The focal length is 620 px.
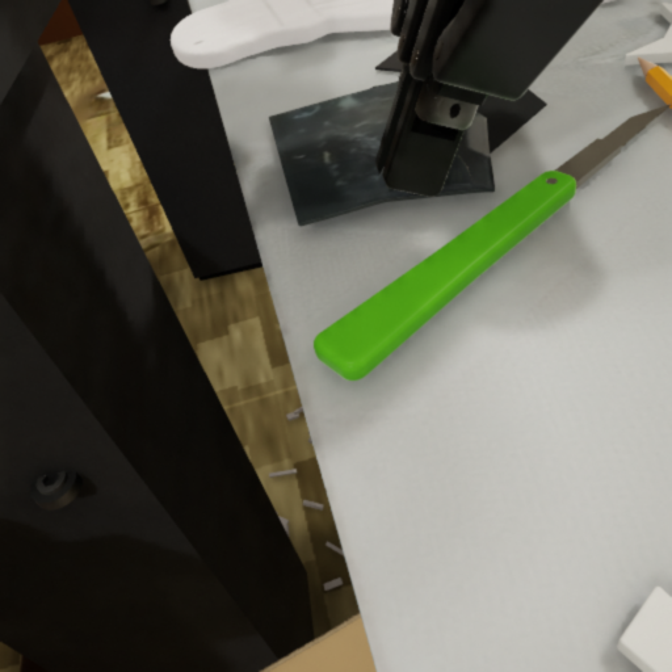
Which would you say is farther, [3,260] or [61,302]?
[61,302]

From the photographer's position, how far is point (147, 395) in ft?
0.973

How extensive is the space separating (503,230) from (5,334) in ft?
0.547

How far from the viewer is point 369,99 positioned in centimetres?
30.5

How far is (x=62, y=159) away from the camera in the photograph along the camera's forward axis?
0.857 feet

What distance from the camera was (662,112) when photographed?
0.247 m

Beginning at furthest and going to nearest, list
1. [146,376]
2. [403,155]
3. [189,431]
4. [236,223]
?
1. [236,223]
2. [189,431]
3. [146,376]
4. [403,155]

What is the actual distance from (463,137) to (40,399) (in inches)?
7.78

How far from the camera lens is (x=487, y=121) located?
10.73 inches

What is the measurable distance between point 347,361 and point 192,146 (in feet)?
2.514

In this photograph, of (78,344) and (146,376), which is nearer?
(78,344)

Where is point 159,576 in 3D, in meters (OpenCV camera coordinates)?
(-0.093, 0.127, 0.327)

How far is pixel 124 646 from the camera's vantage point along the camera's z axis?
1.250 ft

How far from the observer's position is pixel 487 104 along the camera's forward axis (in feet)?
0.927

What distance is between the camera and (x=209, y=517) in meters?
0.349

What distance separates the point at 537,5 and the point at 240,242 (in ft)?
2.827

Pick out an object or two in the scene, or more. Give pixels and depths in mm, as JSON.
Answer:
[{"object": "yellow pencil", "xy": [659, 85], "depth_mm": 257}, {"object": "green utility knife", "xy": [509, 226], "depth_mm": 208}]

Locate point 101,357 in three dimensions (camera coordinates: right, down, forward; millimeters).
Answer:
(-96, 9, 254)
